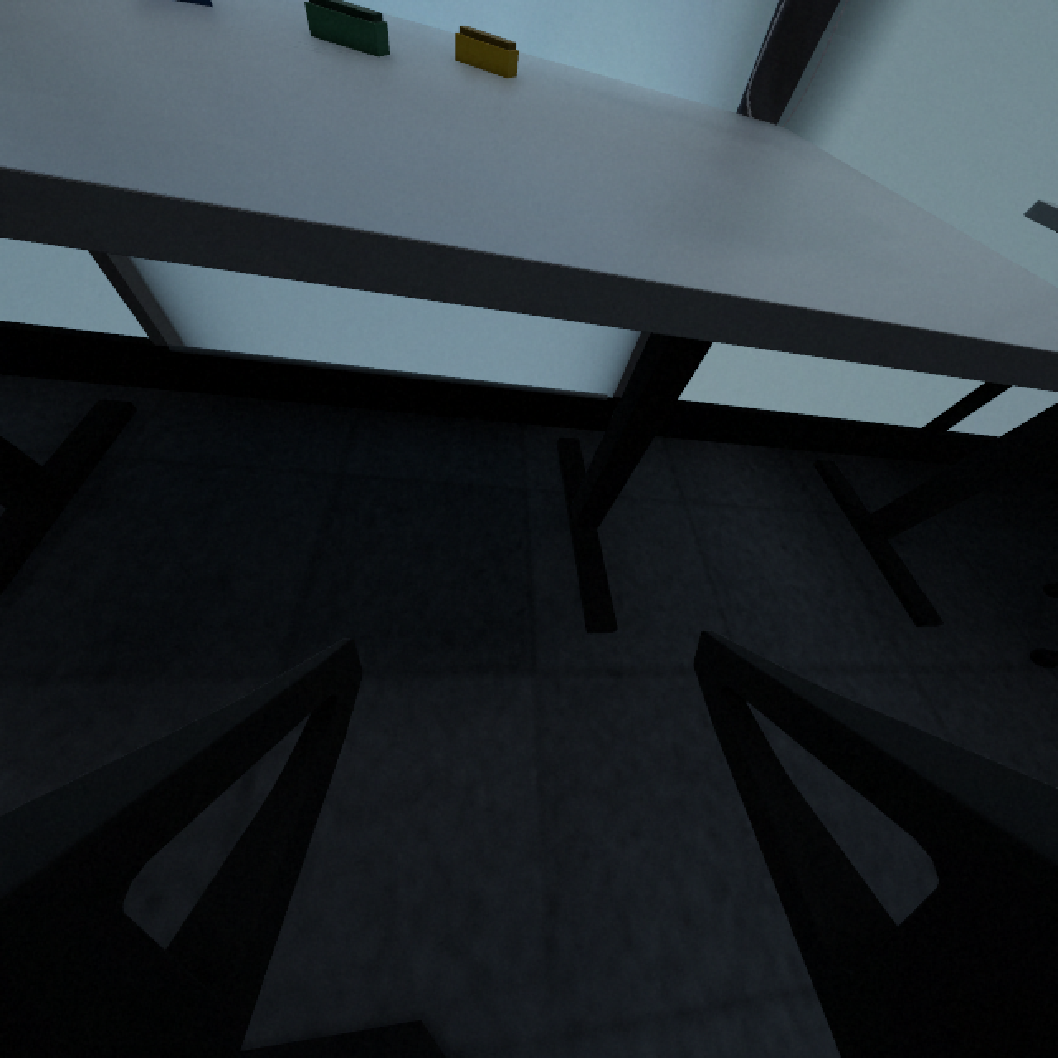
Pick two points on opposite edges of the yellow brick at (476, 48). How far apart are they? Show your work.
Actual size ~ 7.0 cm
Edges: (454, 41), (517, 62)
Apparent size = sqrt((517 - 454)**2 + (62 - 41)**2) = 66 px
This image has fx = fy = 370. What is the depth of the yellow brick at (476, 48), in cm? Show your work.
Distance = focal length * actual size / apparent size = 370 * 7.0 / 66 = 39.2 cm
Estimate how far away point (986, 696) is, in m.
0.95
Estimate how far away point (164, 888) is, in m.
0.53
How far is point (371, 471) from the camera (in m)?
0.99
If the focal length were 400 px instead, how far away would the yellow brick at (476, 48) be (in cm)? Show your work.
Distance = focal length * actual size / apparent size = 400 * 7.0 / 66 = 42.4 cm
